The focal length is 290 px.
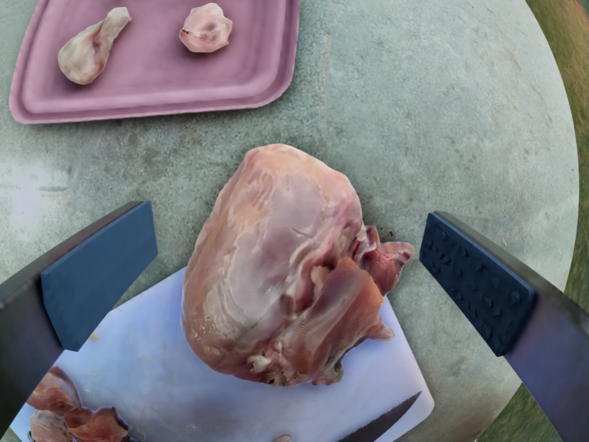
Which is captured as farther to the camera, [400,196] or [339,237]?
[400,196]

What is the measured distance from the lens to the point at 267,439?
0.474 feet

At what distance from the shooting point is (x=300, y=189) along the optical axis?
0.11 metres

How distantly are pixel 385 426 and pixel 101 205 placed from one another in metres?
0.23

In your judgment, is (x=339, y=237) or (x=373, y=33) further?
(x=373, y=33)

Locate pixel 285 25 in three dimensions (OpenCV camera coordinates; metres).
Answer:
(-0.005, -0.107, 0.133)

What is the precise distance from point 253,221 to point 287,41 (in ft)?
0.33

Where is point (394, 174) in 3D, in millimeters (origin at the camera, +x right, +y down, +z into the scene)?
(59, -27, 160)

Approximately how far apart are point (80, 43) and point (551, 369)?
0.22 m

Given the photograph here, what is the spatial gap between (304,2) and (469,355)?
0.28 metres

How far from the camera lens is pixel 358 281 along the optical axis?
5.13 inches

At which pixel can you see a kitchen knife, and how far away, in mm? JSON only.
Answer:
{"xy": [364, 431], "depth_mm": 154}

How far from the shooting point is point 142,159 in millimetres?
133

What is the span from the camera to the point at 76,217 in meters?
0.13

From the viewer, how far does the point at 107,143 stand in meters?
0.13

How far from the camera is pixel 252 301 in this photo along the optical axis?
0.11m

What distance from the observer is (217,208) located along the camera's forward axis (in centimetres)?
11.0

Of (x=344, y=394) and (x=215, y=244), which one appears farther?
(x=344, y=394)
